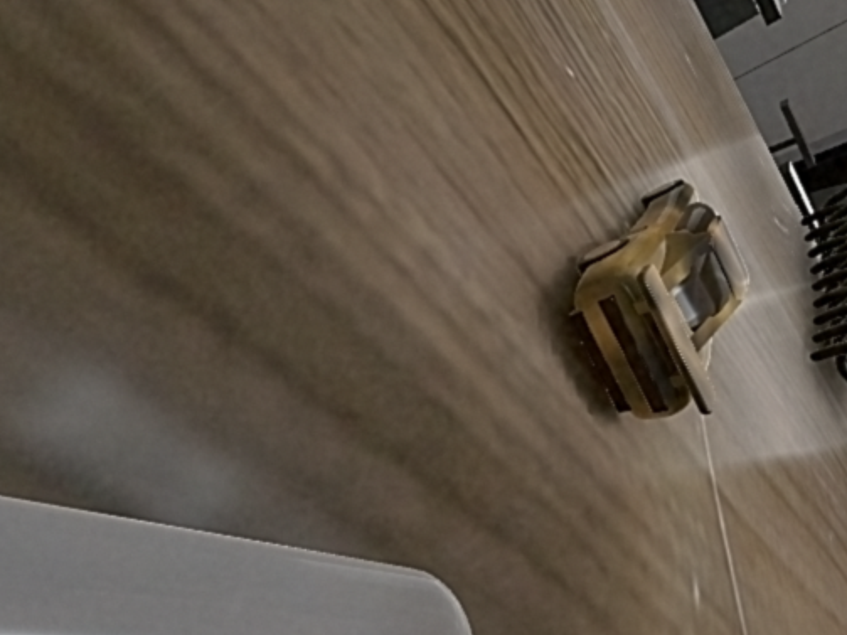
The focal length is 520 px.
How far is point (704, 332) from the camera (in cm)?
8.0
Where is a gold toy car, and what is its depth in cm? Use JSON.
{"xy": [644, 275], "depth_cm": 6.7}
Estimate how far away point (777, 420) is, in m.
0.140
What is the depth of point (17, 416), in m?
0.032
